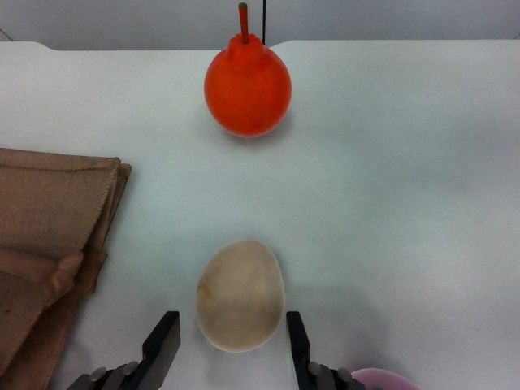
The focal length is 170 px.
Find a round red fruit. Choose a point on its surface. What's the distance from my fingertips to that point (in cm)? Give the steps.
Where the fingertips would meet: at (232, 329), depth: about 8.6 cm
Round red fruit: at (257, 76), depth: about 13.4 cm
Ahead = object depth - fingertip depth = 13.4 - 8.6 = 4.8 cm
Right of the fingertips: about 1.2 cm
Down from the fingertips: about -16.0 cm
Distance = sqrt(ahead^2 + right^2 + down^2) = sqrt(4.8^2 + 1.2^2 + (-16.0)^2) = 16.7 cm
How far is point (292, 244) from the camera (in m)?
0.149
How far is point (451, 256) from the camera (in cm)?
14.5
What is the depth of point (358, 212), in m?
0.160
